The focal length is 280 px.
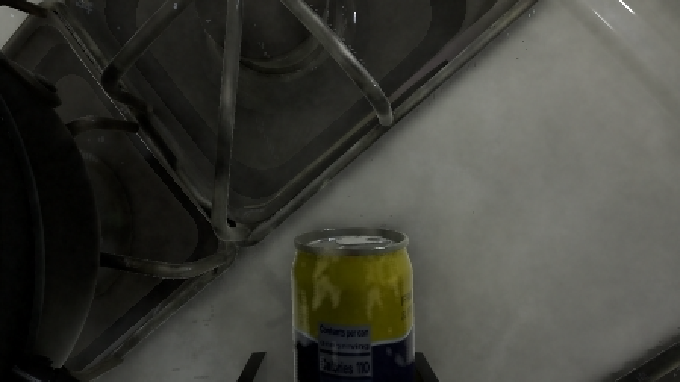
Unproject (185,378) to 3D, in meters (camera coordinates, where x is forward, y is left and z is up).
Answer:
(0.183, 0.099, -0.121)

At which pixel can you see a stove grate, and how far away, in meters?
(132, 53), 0.139 meters

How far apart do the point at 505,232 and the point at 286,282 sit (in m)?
0.126

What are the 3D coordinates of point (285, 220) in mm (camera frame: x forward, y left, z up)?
(166, 32, -17)

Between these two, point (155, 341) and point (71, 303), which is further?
point (155, 341)

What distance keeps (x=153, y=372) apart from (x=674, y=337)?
0.294 meters

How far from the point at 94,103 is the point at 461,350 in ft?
0.956

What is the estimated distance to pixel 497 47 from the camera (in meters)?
0.151

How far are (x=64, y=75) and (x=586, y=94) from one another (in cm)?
33.7

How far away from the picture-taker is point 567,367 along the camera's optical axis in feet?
0.495

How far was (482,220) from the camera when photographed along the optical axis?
15.5 cm

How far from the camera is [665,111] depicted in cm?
14.1

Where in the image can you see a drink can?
(373, 340)

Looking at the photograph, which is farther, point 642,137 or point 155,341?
point 155,341

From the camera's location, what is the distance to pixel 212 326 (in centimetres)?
17.9

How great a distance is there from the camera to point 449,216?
0.515 ft

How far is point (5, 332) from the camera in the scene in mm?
82

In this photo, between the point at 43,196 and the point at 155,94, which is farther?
the point at 155,94

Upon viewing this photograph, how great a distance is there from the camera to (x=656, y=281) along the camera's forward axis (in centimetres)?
14.4
